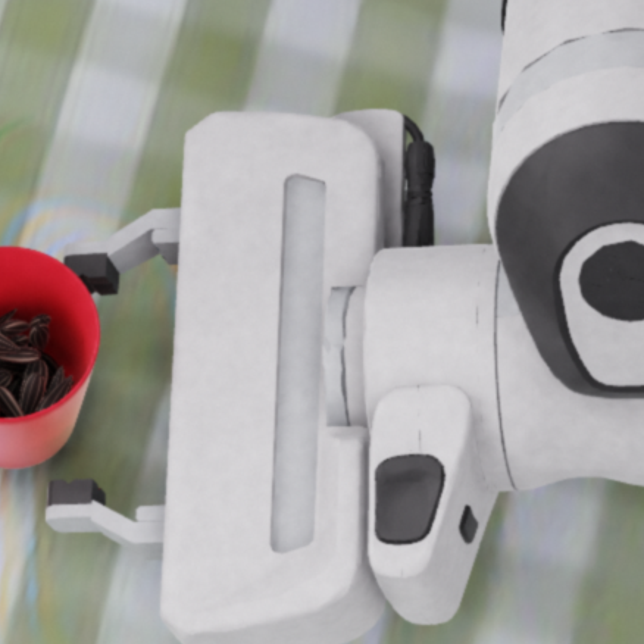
Question: Point (391, 177) — depth? (Unit: cm) Round it.
Answer: 105

Question: Report the depth value at point (275, 81). (Unit: cm) Round it.
Answer: 115

Question: Report the depth value at point (393, 405). (Unit: cm) Round it.
Answer: 98

